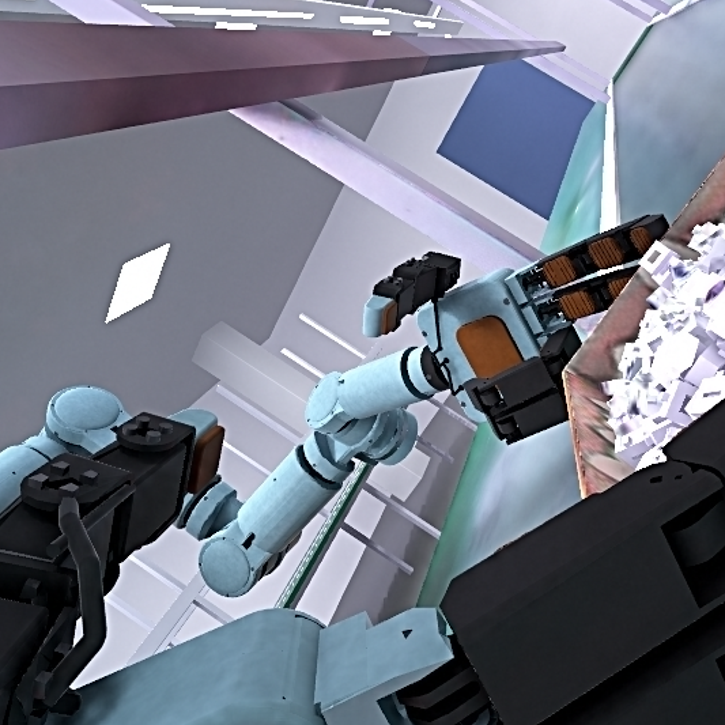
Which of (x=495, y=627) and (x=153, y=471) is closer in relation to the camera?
(x=495, y=627)

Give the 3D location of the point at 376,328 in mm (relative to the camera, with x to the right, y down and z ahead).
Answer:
(9, -23, 424)

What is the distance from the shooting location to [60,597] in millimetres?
129

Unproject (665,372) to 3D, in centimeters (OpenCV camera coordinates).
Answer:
(12.1, 0.3, 25.9)

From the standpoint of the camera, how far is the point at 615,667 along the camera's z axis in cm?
11.0

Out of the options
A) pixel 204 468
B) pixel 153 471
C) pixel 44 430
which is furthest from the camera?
pixel 44 430

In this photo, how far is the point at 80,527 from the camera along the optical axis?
0.13 m

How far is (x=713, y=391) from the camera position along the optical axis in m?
0.23

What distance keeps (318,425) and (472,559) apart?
193 mm

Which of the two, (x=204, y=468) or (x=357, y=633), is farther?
(x=204, y=468)

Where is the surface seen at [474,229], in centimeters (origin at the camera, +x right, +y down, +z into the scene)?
(11.6, -13.9, 66.9)

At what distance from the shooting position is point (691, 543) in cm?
11.4

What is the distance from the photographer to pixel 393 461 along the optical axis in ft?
2.25

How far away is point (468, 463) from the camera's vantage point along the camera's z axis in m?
0.94

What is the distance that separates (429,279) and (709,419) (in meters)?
0.37

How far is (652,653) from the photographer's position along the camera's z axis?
11.8 centimetres

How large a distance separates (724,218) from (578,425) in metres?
0.14

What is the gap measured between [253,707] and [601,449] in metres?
0.23

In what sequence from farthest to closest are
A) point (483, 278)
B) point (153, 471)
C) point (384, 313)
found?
1. point (483, 278)
2. point (384, 313)
3. point (153, 471)

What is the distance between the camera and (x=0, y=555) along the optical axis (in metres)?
0.13

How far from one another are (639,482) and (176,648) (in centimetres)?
9.4

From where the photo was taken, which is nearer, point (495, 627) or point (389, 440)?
point (495, 627)

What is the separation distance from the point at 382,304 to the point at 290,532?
0.36 meters
